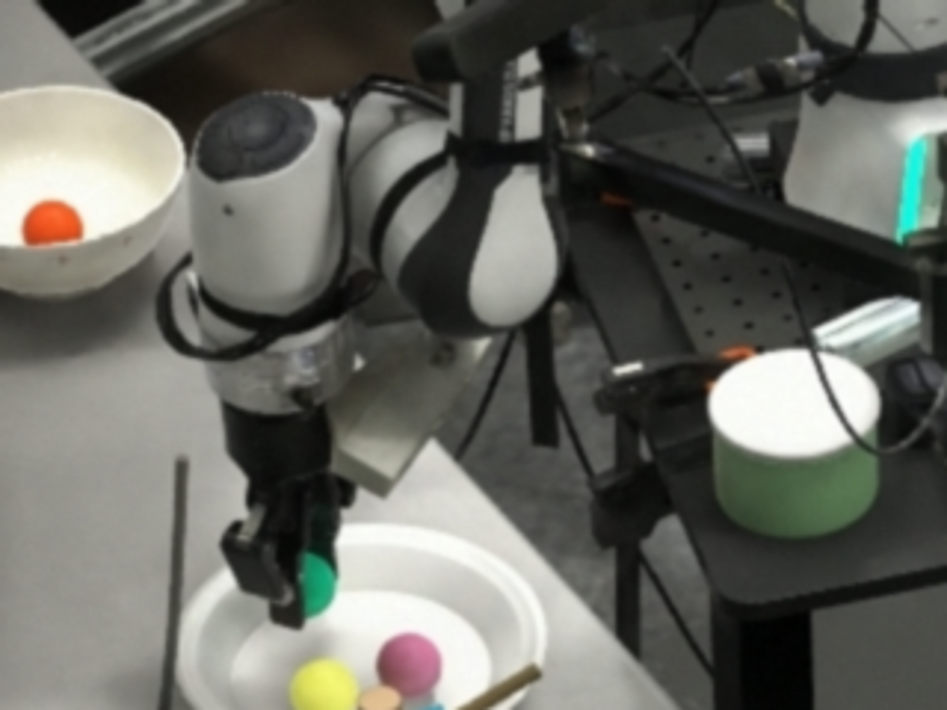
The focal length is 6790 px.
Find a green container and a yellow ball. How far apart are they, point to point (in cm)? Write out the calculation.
Green container: at (803, 486), depth ~ 408.0 cm
Yellow ball: at (318, 678), depth ~ 402.7 cm
Offset in the image plane ~ 30.9 cm
Depth offset = 408.0 - 402.7 = 5.3 cm
Distance = sqrt(offset in the image plane**2 + depth offset**2) = sqrt(30.9**2 + 5.3**2) = 31.4 cm
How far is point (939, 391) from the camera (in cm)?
415.6
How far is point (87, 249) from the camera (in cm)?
431.2
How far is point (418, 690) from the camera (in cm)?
405.3
